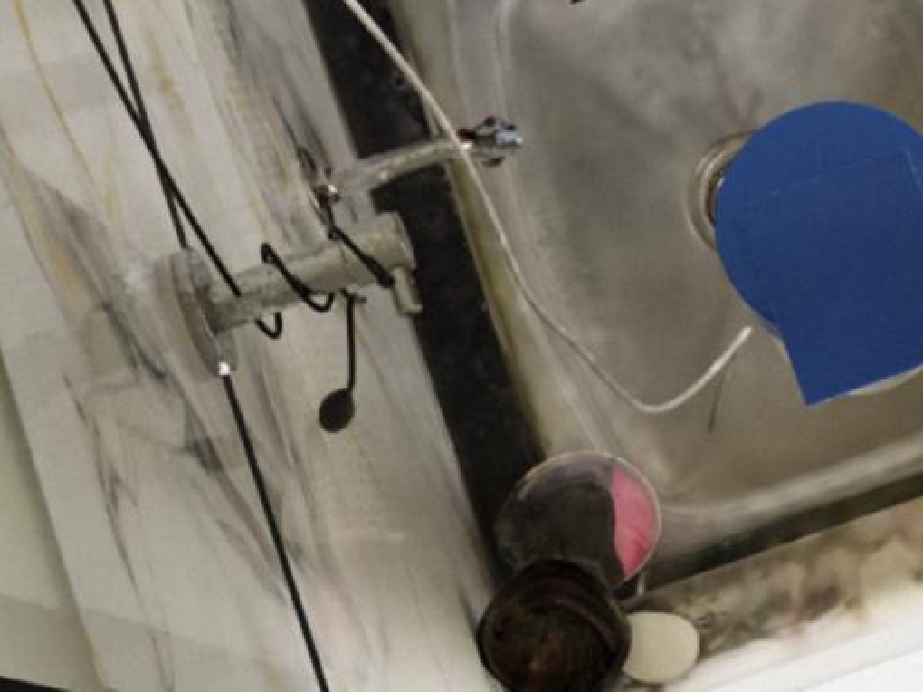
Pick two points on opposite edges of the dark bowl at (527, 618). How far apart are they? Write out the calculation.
True size ≈ 11.1 cm
Opposite edges: (478, 624), (629, 624)
Size in pixels = 629 - 478 = 151 px
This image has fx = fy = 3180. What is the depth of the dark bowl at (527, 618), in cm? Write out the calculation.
Depth = focal length * true size / size in pixels = 3180 * 11.1 / 151 = 233.8 cm
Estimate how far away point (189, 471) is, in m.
1.560
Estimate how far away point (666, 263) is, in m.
2.781
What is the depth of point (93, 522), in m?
1.332
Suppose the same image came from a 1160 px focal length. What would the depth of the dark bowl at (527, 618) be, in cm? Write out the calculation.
Depth = focal length * true size / size in pixels = 1160 * 11.1 / 151 = 85.3 cm
